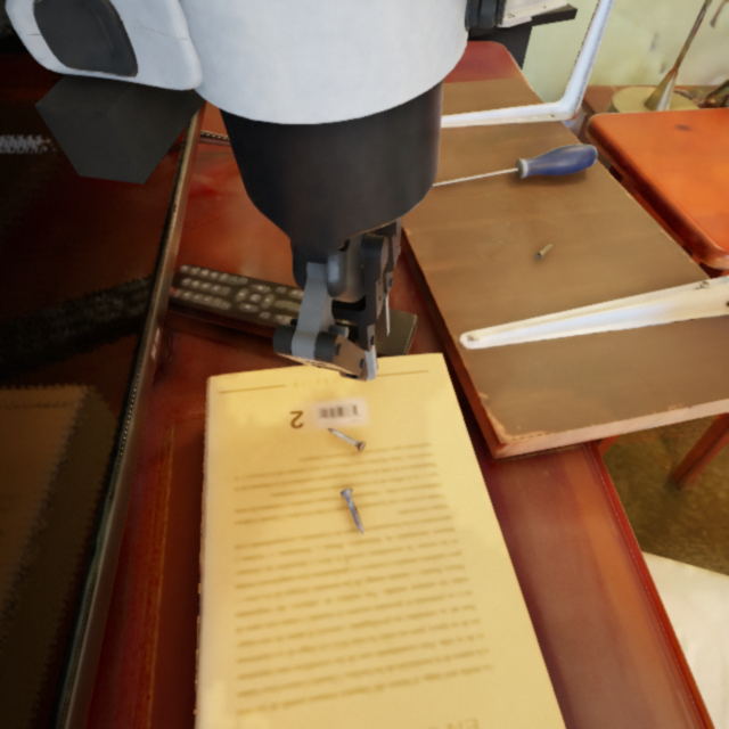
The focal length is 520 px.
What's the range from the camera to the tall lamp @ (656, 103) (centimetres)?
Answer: Roughly 100.2 cm from the viewpoint.
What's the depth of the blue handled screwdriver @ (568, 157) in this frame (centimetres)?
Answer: The camera is 50.8 cm from the blue handled screwdriver @ (568, 157).
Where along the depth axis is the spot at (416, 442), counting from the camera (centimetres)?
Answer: 30.5 cm from the camera.
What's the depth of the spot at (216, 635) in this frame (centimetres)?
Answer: The camera is 23.7 cm from the spot at (216, 635).
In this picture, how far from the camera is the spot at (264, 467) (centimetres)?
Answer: 29.1 cm or so.
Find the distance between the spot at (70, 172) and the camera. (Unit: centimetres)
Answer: 24.4 cm.
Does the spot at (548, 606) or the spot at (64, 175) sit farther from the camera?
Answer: It would be the spot at (548, 606).
